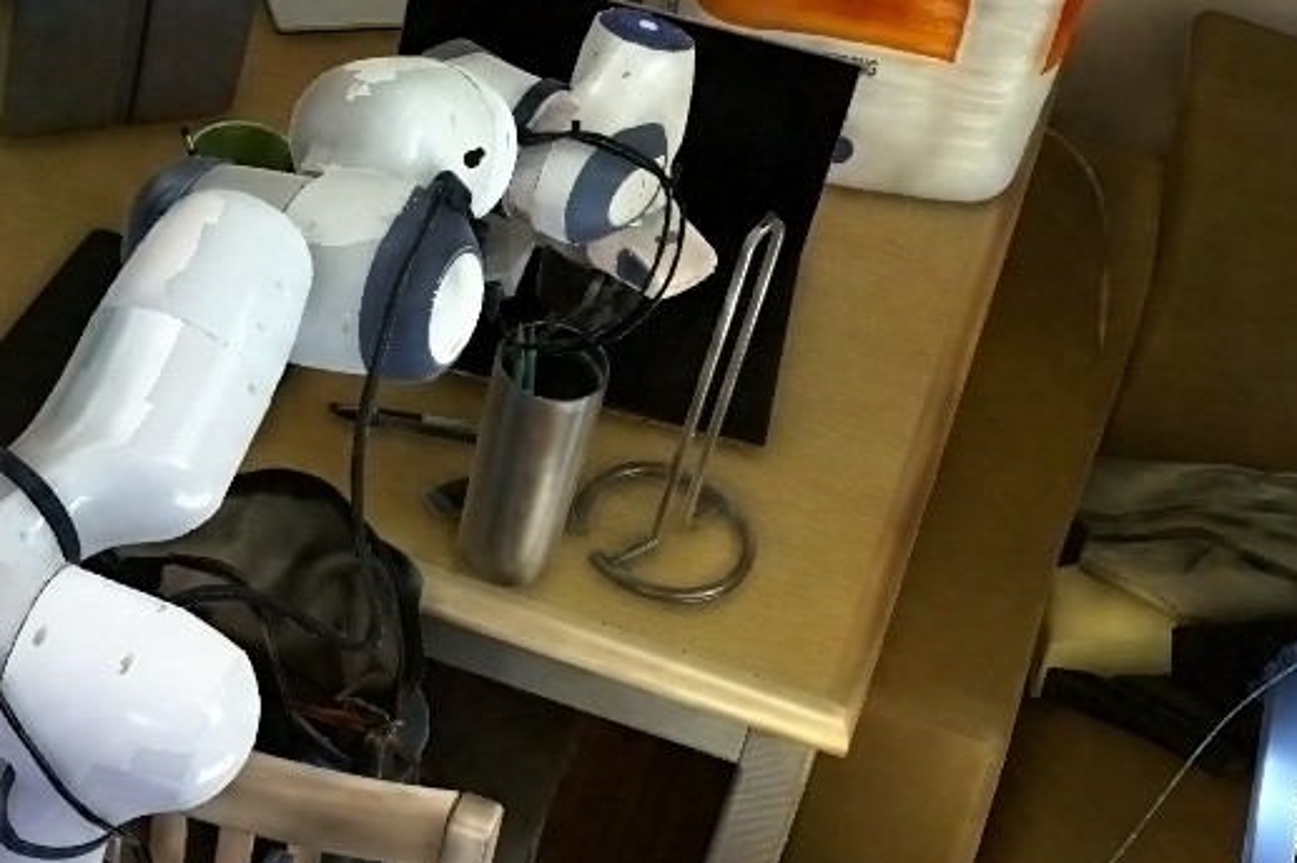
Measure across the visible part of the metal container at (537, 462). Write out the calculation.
True size ≈ 7.5 cm
Edge pixels: (474, 449), (579, 472)
Size in pixels = sqrt((579 - 474)^2 + (472 - 449)^2) = 107 px
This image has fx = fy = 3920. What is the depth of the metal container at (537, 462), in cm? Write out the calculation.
Depth = focal length * true size / size in pixels = 3920 * 7.5 / 107 = 274.8 cm
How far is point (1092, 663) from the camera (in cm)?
324.0
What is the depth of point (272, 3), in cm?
320.3
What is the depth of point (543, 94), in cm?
266.3
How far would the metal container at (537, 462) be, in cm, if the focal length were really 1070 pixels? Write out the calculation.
Depth = focal length * true size / size in pixels = 1070 * 7.5 / 107 = 75.0 cm
